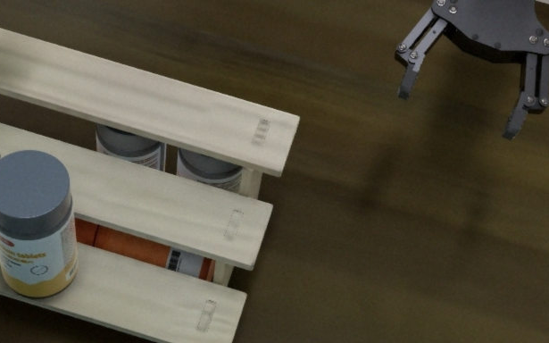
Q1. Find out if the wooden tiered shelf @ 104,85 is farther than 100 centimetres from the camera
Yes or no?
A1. no

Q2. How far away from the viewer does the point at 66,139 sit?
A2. 78.0 centimetres

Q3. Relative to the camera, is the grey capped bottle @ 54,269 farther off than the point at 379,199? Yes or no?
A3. no

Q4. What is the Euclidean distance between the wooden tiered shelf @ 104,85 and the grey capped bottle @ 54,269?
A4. 13.9 centimetres

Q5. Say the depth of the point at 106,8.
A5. 87.8 centimetres

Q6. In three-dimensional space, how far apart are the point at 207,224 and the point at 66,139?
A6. 19.5 centimetres

